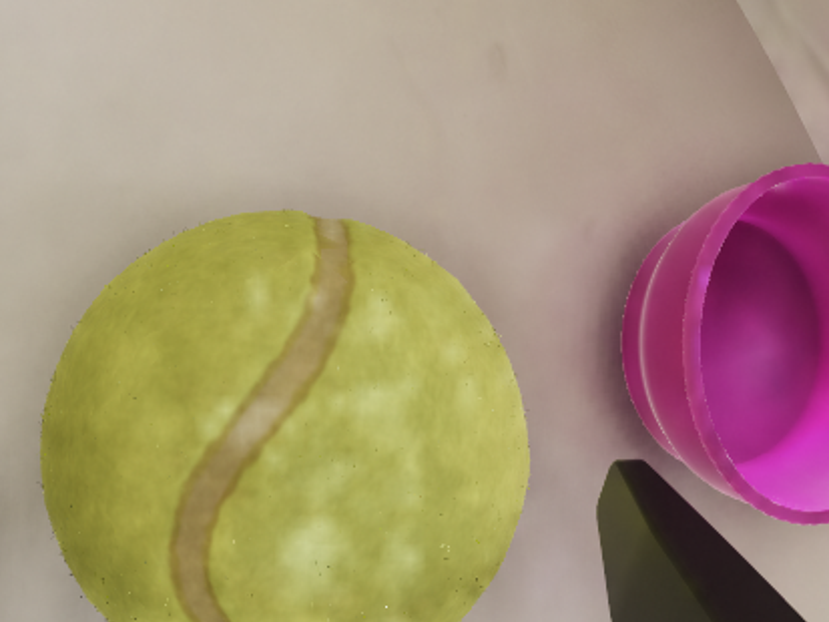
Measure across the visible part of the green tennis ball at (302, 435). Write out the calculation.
Actual size ~ 5.6 cm
Edge pixels: (96, 608), (471, 296)
Apparent size = sqrt((471 - 96)**2 + (608 - 296)**2) = 488 px
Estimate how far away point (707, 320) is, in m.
0.153
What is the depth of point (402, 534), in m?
0.086
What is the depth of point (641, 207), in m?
0.153
